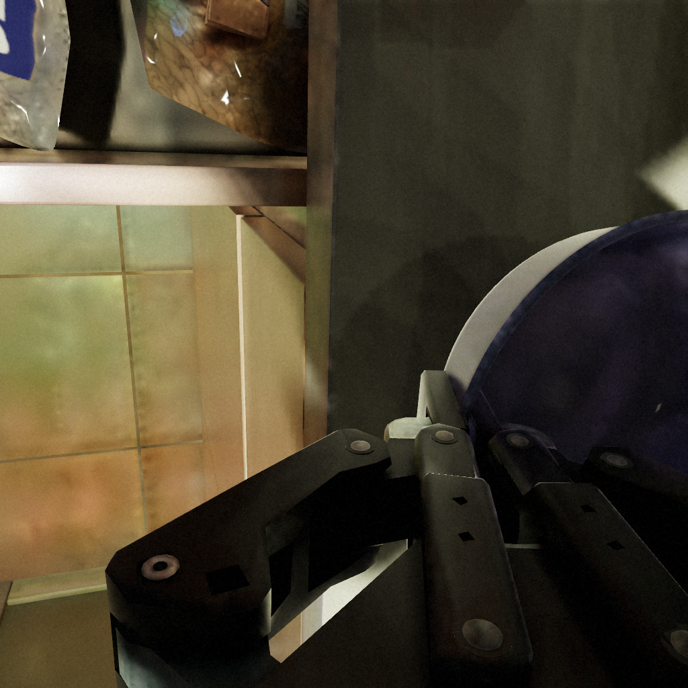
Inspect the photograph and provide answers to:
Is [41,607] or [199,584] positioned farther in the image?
[41,607]

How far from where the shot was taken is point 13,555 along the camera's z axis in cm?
118.8

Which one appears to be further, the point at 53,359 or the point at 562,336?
the point at 53,359

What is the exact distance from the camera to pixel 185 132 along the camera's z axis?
36.2 cm

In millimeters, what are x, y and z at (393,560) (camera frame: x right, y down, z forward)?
(21, 90, 249)

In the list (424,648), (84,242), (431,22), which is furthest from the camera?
(84,242)

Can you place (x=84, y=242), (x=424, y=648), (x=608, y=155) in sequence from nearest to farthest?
(x=424, y=648)
(x=608, y=155)
(x=84, y=242)

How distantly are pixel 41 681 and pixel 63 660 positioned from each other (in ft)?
0.153

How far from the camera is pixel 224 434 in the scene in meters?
0.656

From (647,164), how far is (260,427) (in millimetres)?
277

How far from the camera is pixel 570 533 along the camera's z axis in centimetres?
9.1

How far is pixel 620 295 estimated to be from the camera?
0.193m

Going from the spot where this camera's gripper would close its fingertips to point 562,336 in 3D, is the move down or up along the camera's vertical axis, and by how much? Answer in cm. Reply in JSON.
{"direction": "up", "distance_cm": 1.9}

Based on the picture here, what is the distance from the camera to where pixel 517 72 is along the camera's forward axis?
0.637ft

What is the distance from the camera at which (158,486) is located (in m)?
1.227

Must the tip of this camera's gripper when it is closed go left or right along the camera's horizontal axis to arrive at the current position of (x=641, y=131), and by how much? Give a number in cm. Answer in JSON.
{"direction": "right", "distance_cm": 7.9}

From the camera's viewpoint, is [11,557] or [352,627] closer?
[352,627]

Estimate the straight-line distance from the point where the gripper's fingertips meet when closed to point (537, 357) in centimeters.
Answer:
4.1

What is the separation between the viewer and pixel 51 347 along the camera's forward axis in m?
1.075

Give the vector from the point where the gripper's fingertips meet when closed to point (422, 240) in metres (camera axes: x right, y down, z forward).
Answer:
(-0.001, -0.052, 0.033)

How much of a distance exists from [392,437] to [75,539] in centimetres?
127.2

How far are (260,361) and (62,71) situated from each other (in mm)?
189

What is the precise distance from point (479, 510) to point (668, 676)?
0.106 feet

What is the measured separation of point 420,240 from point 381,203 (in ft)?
0.064

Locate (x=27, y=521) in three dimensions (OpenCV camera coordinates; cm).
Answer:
(-62.2, 34.8, 117.2)

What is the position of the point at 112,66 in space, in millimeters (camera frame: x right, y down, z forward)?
(-132, -158, 340)

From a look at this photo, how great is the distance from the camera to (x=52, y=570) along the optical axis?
4.012 feet
